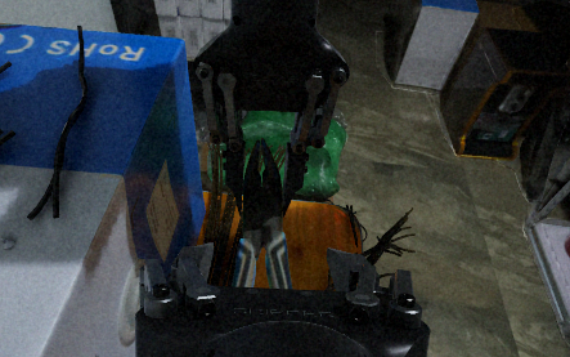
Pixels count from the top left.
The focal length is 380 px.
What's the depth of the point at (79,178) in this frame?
I'd estimate 22.0 centimetres.
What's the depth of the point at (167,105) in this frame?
I'd estimate 31.6 centimetres.
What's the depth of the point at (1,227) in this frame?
I'd estimate 19.3 centimetres.
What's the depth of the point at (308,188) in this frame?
I'd estimate 95.8 centimetres.
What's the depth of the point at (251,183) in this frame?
I'd estimate 30.6 centimetres.
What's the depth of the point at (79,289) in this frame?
I'd estimate 18.2 centimetres.
